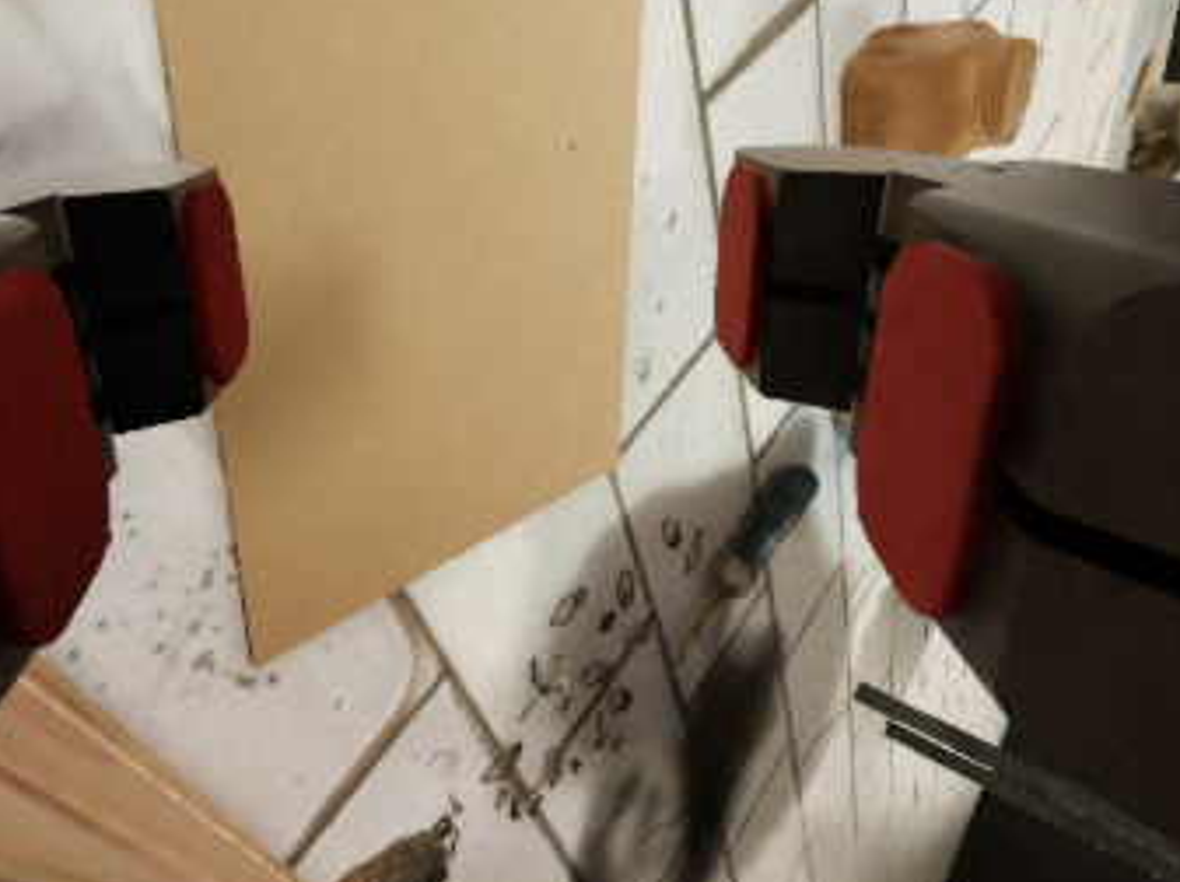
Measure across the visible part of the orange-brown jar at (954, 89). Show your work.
True size: about 11.6 cm
Edge pixels: (841, 89), (1032, 89)
Apparent size = 1032 - 841 = 191 px
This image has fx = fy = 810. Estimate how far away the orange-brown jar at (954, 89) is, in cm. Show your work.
Depth = focal length * true size / apparent size = 810 * 11.6 / 191 = 49.2 cm
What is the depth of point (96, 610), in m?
0.23
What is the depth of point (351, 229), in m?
0.26
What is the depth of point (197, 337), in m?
0.14
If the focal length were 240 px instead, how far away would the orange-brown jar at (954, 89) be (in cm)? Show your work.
Depth = focal length * true size / apparent size = 240 * 11.6 / 191 = 14.6 cm
